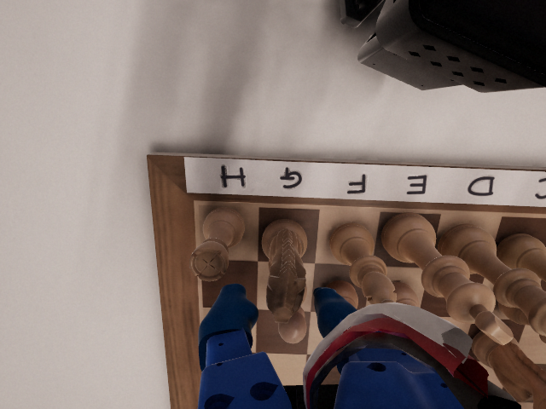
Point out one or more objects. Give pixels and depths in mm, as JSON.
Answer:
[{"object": "light tan rook", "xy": [228, 233], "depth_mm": 180}, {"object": "light tan king", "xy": [473, 300], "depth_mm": 126}, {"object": "beige bishop", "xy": [355, 242], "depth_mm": 184}, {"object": "paper strip", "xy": [350, 186], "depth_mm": 191}, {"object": "light tan knight", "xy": [278, 241], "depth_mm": 175}]

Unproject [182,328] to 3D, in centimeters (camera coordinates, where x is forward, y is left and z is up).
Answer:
(22.9, 6.8, -9.4)

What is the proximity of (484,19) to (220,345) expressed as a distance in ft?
0.402

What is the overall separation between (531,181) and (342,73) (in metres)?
0.135

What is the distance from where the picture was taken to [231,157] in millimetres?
191

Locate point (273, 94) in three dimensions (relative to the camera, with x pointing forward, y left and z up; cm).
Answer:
(18.8, 0.0, 6.9)

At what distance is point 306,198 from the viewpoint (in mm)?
196

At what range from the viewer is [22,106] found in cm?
19.3

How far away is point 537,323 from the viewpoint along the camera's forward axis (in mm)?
134

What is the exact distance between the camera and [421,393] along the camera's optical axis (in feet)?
0.231

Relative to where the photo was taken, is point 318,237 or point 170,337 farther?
point 170,337

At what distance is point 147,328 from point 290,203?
159 mm

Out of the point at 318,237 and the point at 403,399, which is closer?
the point at 403,399

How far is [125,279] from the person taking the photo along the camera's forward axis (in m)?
0.231

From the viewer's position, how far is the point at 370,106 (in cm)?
19.0

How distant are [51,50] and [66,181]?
0.266ft

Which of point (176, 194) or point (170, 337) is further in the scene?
point (170, 337)

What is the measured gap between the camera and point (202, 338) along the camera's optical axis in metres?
0.105
